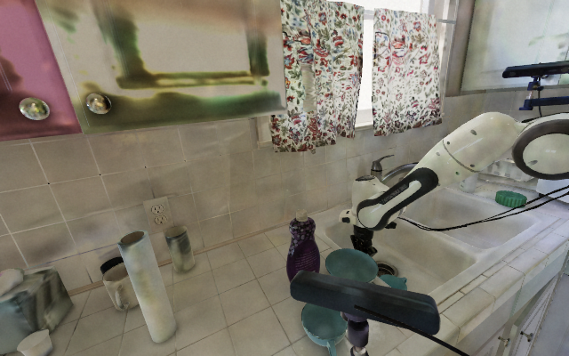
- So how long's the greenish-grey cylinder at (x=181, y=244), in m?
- Around 0.147 meters, longest side.
